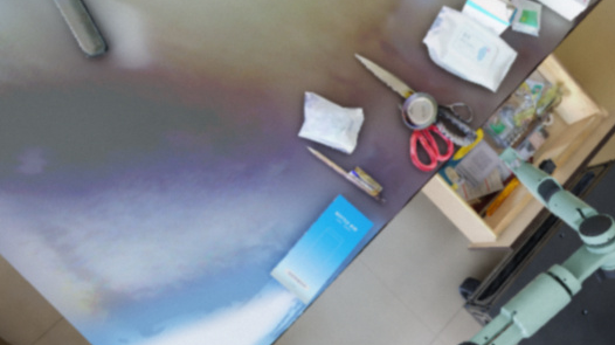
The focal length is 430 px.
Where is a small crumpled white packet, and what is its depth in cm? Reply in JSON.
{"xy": [339, 119], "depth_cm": 76.7}
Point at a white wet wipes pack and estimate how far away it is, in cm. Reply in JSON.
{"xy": [455, 32], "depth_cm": 81.7}
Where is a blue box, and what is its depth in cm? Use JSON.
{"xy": [309, 267], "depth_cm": 71.5}
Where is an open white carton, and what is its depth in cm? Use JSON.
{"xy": [481, 1], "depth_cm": 78.9}
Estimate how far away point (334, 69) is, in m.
0.809
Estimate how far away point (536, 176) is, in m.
0.852
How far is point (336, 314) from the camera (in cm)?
127.7
